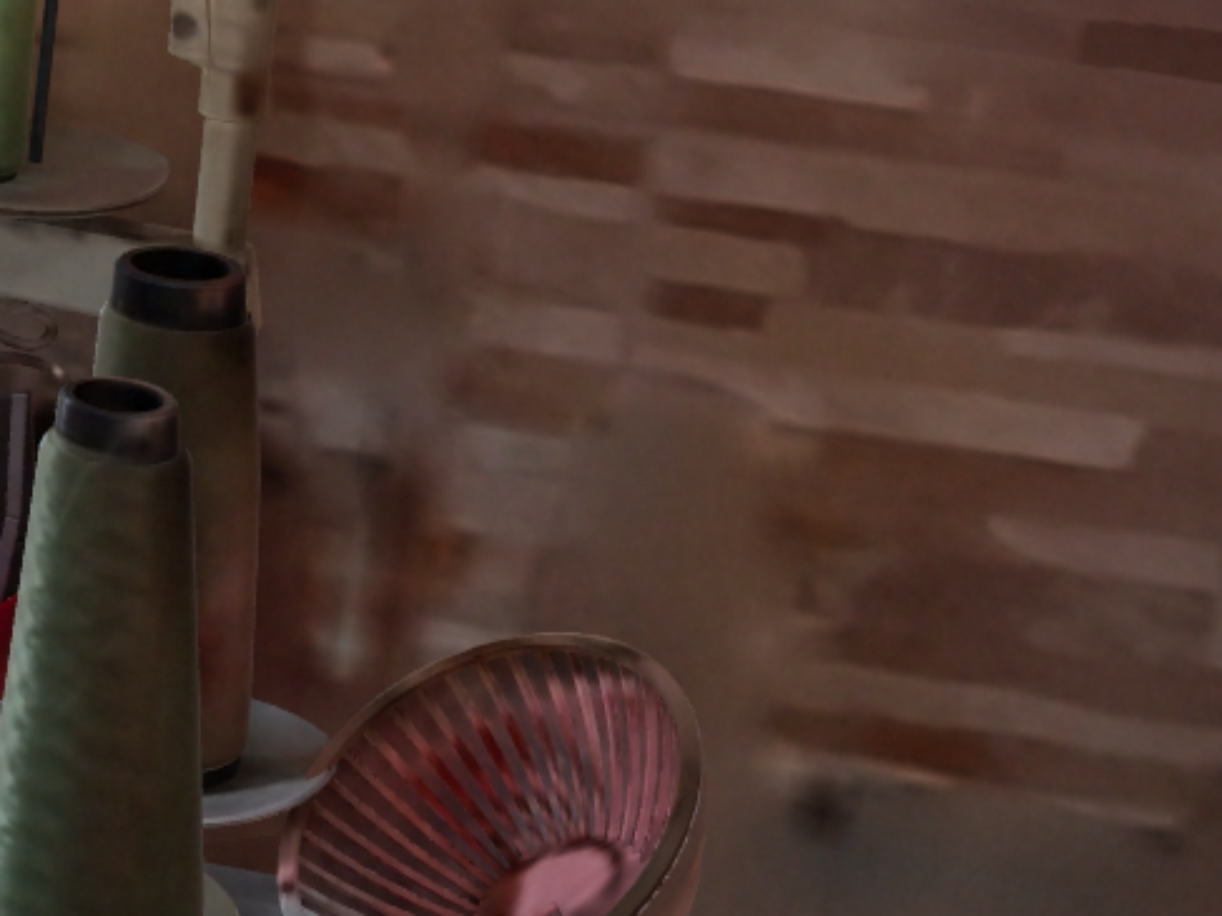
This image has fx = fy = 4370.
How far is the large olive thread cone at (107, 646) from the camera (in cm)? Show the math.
Real span: about 5.7 cm
Edge pixels: (10, 646), (197, 646)
Span in pixels = 197 - 10 = 187 px
Distance = focal length * real span / span in pixels = 4370 * 5.7 / 187 = 133.2 cm
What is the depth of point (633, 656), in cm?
143.0
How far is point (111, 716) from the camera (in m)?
1.282
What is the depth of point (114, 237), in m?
1.494
